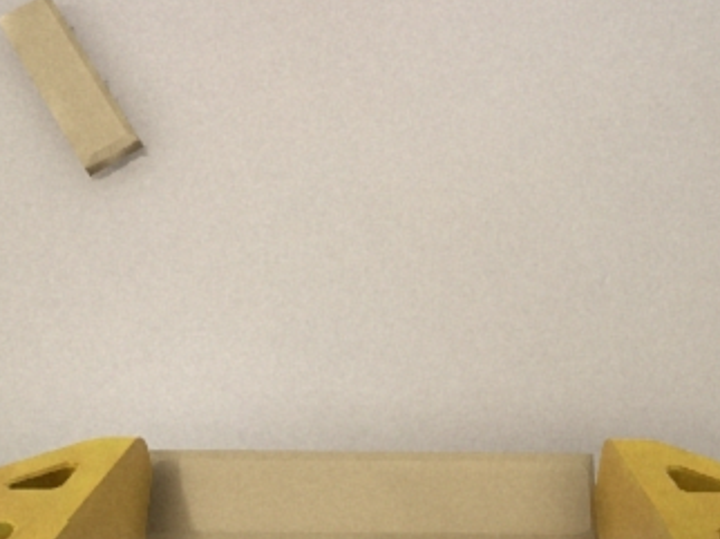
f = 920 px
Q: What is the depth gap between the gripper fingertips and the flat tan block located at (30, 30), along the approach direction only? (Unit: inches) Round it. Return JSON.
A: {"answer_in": 4}
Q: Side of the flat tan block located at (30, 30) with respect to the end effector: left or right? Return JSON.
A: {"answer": "left"}
